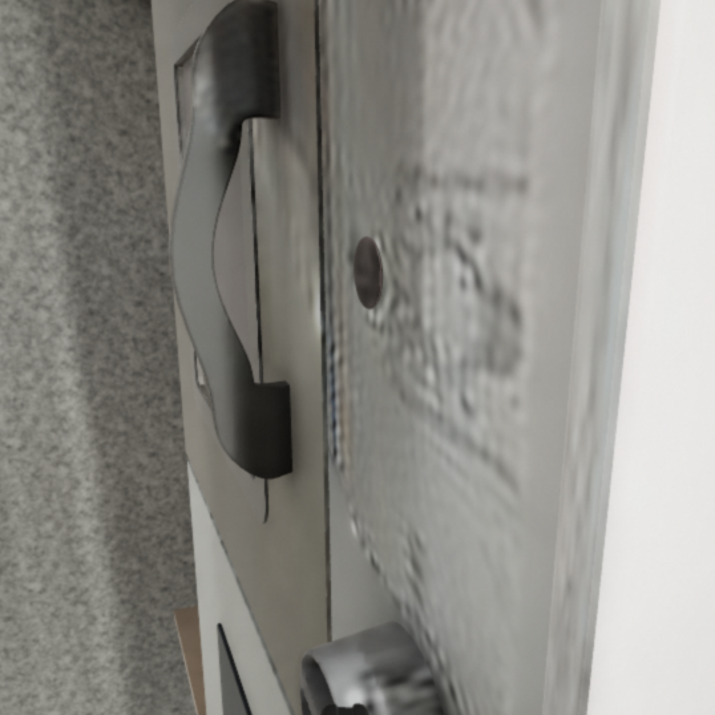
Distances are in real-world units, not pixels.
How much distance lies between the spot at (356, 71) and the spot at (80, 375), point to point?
63cm

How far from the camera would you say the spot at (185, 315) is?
21cm

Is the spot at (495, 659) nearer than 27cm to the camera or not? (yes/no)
yes

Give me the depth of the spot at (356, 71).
15cm

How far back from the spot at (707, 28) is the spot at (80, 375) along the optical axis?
64cm

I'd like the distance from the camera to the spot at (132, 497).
75cm

